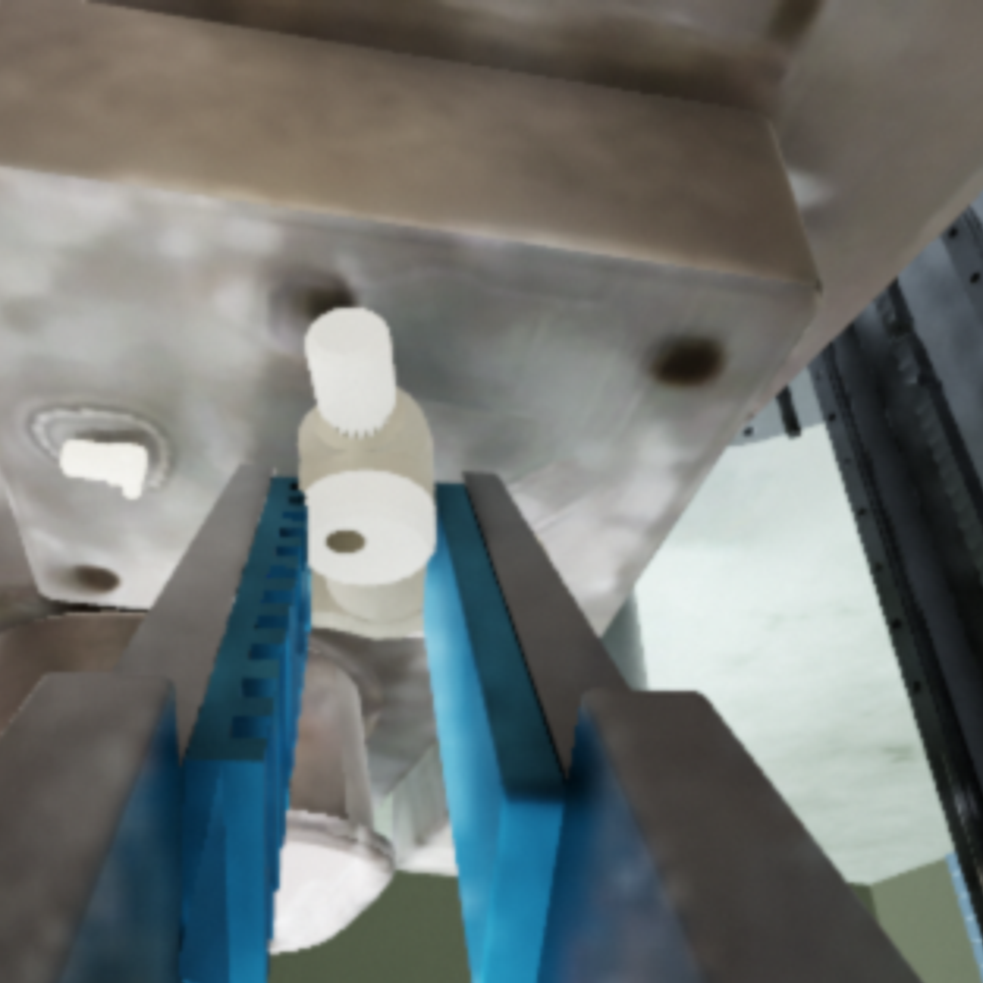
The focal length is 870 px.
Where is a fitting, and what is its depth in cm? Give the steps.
Position in the image: (350, 438)
Endpoints: (298, 475), (432, 470)
Size in pixels = √((432 - 298)² + (475 - 470)²) = 134 px
Actual size ≈ 1.3 cm
Depth = focal length · actual size / size in pixels = 870 · 1.3 / 134 = 8.4 cm
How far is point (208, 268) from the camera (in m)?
0.10
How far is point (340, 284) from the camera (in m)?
0.10
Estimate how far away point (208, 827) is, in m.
0.04
